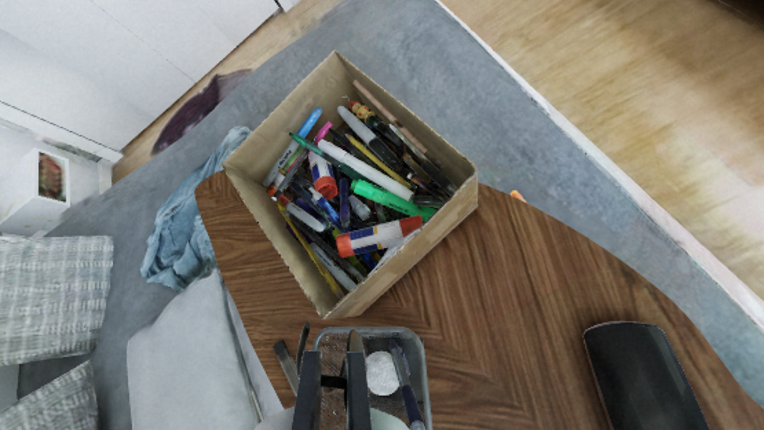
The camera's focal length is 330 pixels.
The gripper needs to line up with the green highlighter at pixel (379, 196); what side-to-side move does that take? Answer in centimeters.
Right by 4.8cm.
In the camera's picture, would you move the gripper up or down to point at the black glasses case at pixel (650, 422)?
Down.
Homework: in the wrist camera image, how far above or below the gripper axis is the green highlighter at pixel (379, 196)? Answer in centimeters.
Up by 0.6cm.
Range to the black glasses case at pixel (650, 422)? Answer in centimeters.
Roughly 26.6cm.
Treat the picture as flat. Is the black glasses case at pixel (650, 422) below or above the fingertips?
Below.
